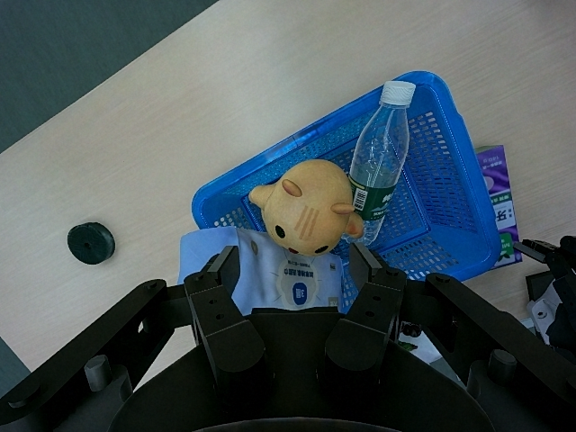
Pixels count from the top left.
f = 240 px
The horizontal and vertical correction to target the blue basket at 434,99 is 16.1cm right and 12.5cm up.
The horizontal and vertical correction to target the plush toy at 315,221 is 2.0cm right and 0.4cm up.
The horizontal and vertical correction to target the spot at pixel 519,125 is 34.4cm right and 10.6cm up.
The horizontal and vertical correction to target the spot at pixel 297,219 is 0.4cm right and 0.7cm up.
The horizontal and vertical correction to target the spot at pixel 454,77 is 24.0cm right and 17.4cm up.
